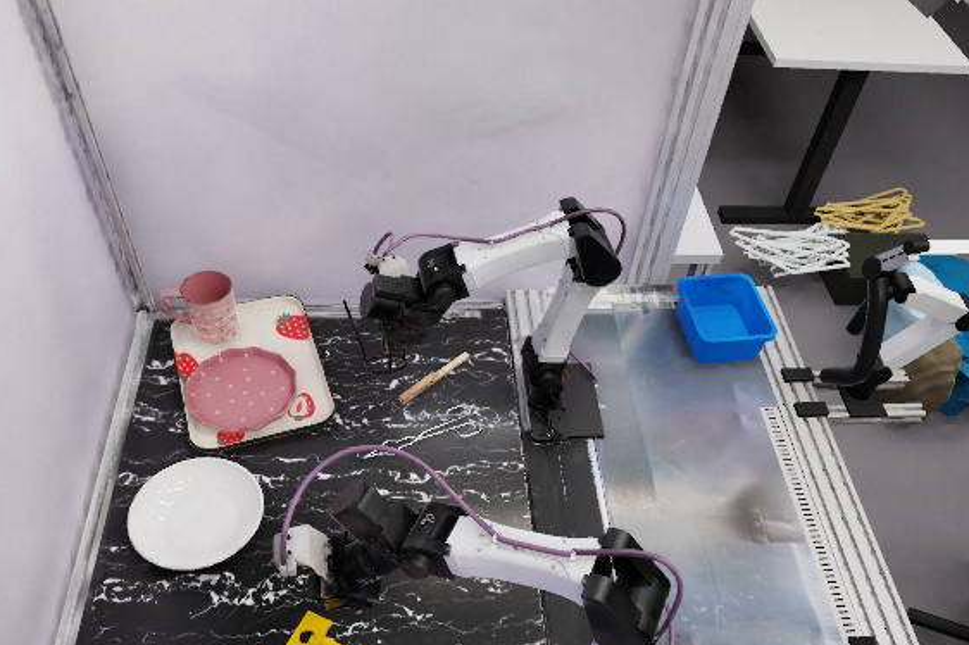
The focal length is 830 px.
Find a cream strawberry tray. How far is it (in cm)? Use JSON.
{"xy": [261, 326], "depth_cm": 166.2}
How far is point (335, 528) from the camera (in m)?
1.399
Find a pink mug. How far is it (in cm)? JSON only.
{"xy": [211, 328], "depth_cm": 157.8}
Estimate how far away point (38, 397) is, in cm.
126.0
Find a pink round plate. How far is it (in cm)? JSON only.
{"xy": [252, 395], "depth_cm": 154.1}
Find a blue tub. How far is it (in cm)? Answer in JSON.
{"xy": [721, 300], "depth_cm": 182.6}
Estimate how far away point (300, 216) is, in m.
1.626
